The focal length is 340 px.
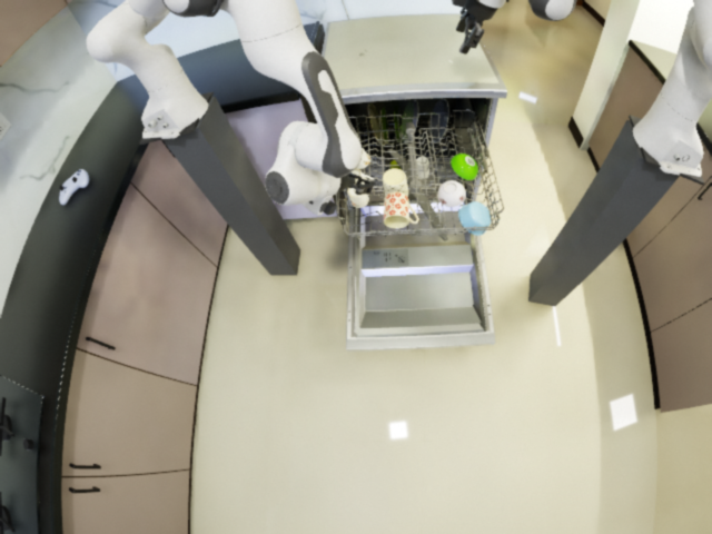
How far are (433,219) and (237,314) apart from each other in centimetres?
104.6

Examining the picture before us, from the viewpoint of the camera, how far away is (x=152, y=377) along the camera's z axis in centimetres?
110.5

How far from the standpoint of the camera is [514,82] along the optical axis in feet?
6.914

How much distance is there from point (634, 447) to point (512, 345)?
0.828 metres

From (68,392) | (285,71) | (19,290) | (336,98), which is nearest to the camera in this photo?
(285,71)

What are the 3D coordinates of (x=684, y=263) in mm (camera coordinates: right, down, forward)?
(1356, -16, 951)

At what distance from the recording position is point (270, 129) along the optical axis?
3.820ft

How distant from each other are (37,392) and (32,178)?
0.912m

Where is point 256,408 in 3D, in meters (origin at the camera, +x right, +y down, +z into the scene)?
(-0.444, 0.633, 1.397)

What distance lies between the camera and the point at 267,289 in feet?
5.398

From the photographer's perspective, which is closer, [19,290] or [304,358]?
[19,290]

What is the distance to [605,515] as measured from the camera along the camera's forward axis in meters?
0.936

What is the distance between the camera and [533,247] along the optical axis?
5.062 ft

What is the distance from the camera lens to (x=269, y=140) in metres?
1.217

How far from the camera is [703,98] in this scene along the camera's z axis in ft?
1.224

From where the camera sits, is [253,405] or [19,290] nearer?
[19,290]

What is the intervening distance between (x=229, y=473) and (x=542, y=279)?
159.9 centimetres
